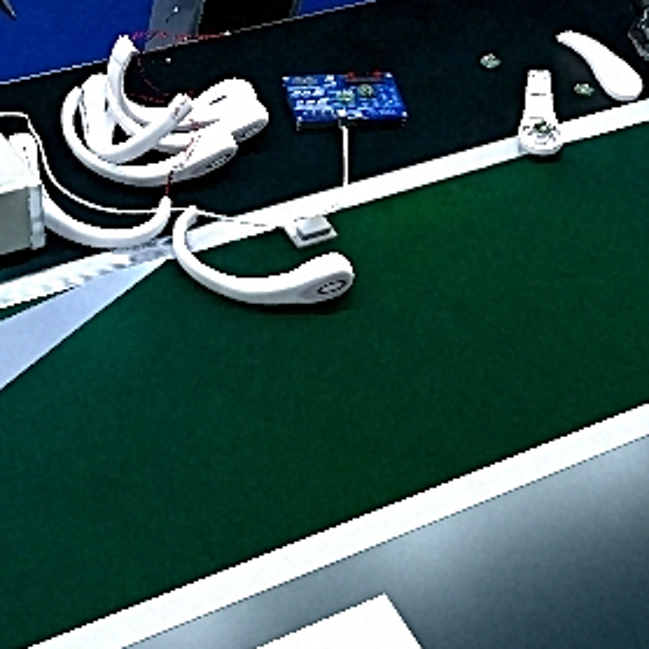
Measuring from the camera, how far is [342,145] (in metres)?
2.03

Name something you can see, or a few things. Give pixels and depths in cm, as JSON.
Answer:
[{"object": "blue test circuit board", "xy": [386, 108], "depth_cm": 207.6}, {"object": "white curved casing", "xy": [108, 236], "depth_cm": 180.6}, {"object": "white housing shell", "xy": [540, 87], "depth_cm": 216.0}]

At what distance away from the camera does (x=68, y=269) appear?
1.79 meters

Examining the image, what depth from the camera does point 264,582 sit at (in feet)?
4.95

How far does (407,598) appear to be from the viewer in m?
1.52

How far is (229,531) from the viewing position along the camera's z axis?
5.080 ft

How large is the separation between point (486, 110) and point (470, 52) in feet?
0.47

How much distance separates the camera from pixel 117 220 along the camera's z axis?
6.116ft

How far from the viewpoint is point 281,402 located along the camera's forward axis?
168.7 centimetres

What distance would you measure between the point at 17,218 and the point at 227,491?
0.45 meters

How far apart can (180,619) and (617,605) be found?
0.48 meters

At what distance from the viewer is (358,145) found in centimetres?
203.7

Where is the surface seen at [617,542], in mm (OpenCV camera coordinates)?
(334, 249, 1609)

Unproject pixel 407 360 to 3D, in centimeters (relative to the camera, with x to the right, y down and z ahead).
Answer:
(10.3, 4.5, 176.2)

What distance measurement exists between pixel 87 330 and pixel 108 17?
1.88 meters
